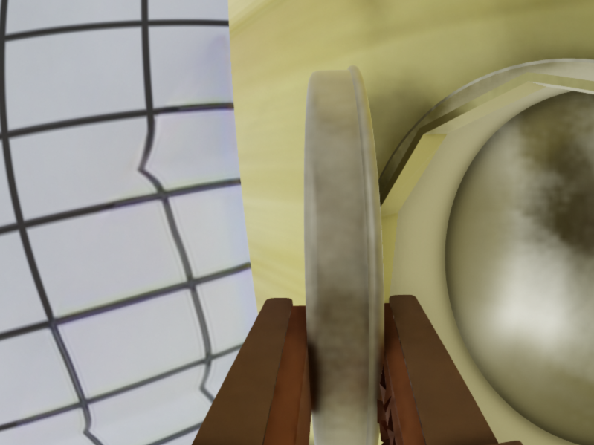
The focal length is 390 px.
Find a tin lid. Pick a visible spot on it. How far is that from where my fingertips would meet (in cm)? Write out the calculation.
Where the fingertips would meet: pixel (341, 335), depth ≈ 6.3 cm
Tin lid: pixel (331, 99), depth ≈ 6.1 cm
Ahead = object depth − fingertip depth = 6.1 − 6.3 = -0.2 cm
Right of the fingertips ≈ -0.2 cm
Down from the fingertips ≈ -3.8 cm
Total distance = √(ahead² + right² + down²) = √((-0.2)² + (-0.2)² + (-3.8)²) = 3.8 cm
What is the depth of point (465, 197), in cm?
10.5
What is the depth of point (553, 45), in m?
0.075
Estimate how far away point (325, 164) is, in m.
0.053
